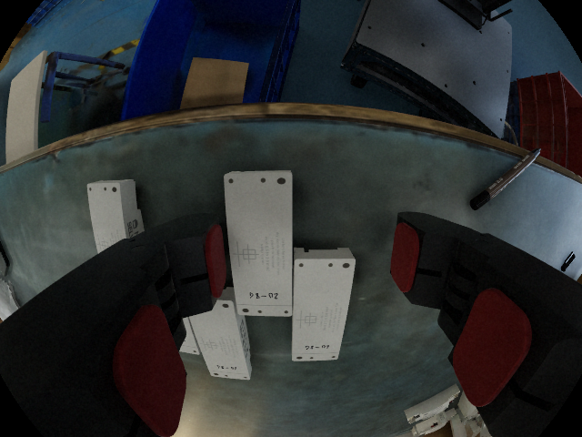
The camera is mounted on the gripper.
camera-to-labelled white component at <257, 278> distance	0.132m
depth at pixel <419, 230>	0.095m
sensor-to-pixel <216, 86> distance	0.764m
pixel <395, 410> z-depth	0.229m
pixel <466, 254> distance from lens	0.069m
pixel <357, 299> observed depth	0.165m
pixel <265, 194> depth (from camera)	0.119m
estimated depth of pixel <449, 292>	0.077m
